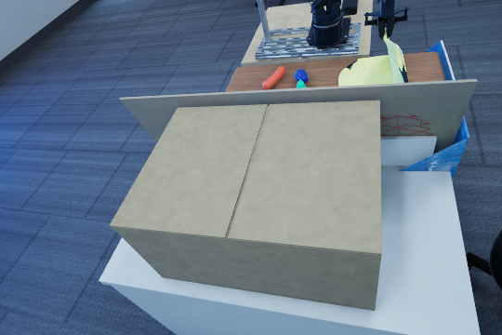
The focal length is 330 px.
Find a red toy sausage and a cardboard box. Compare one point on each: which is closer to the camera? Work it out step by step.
Red toy sausage: at (274, 77), depth ≈ 105.9 cm
Cardboard box: at (254, 196), depth ≈ 61.1 cm
Depths: 61.1 < 105.9
Closer: cardboard box
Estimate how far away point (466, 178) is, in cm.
142.1
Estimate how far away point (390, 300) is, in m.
0.670
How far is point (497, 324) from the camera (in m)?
1.049
